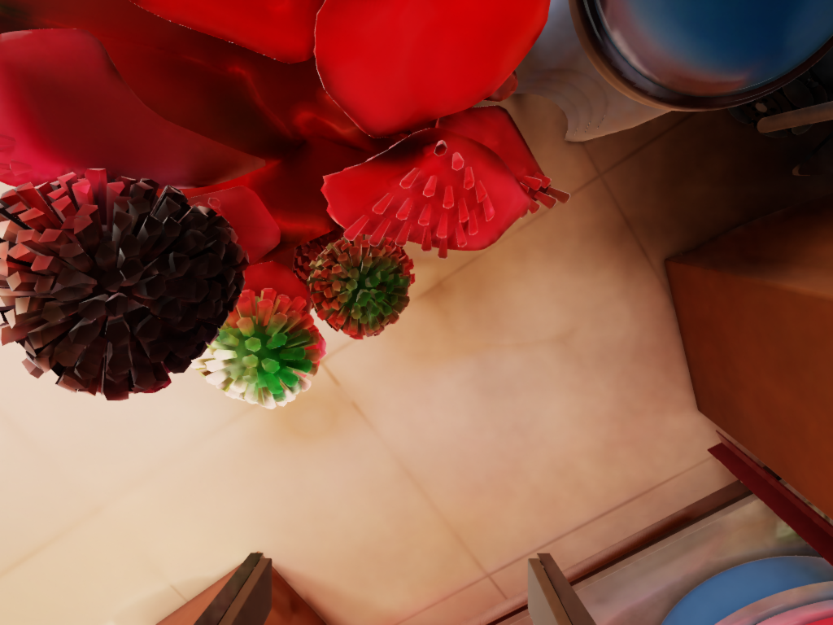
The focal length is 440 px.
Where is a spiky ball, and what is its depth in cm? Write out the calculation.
Location: (345, 271)
Opposite edges: (307, 279), (408, 293)
Size in pixels = sqrt((408 - 307)^2 + (293 - 279)^2) = 102 px
Real size ≈ 8.9 cm
Distance from the camera = focal length * real size / size in pixels = 440 * 8.9 / 102 = 38.4 cm
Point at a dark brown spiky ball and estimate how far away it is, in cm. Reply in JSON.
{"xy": [114, 271], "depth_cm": 20.2}
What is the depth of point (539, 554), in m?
0.129
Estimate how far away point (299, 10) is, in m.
0.292
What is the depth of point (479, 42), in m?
0.263
